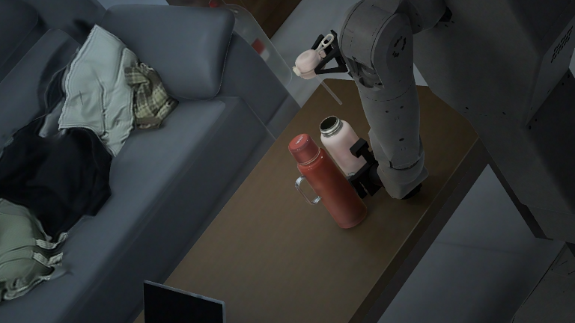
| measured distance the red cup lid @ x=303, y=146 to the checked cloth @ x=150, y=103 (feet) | 4.2 |
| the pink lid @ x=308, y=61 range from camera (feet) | 11.8 |
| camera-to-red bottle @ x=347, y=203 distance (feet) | 11.9 |
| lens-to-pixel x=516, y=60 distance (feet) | 9.2 |
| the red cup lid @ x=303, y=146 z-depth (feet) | 11.6 |
